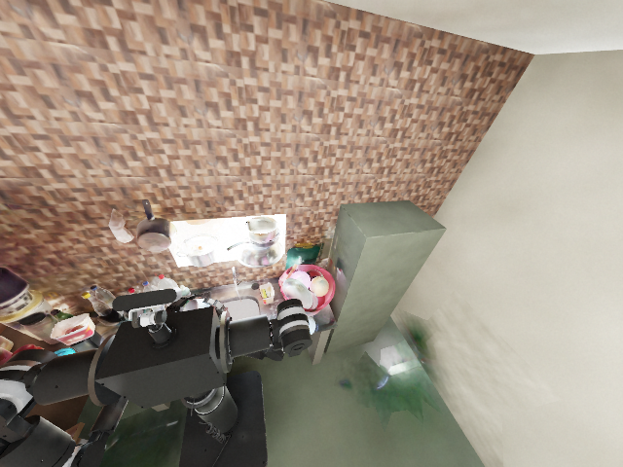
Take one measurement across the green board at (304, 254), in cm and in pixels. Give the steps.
Real size ≈ 29.1 cm
Endpoints: (286, 259), (319, 252)
Size in pixels = √((319 − 286)² + (259 − 252)²) = 34 px
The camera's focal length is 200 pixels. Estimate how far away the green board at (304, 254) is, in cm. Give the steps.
Distance from the camera = focal length × real size / size in pixels = 200 × 29.1 / 34 = 171.2 cm
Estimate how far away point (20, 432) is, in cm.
58.1
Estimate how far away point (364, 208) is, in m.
1.437
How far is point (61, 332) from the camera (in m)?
1.127
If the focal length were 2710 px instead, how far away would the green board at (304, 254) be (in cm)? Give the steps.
Distance from the camera = focal length × real size / size in pixels = 2710 × 29.1 / 34 = 2319.4 cm
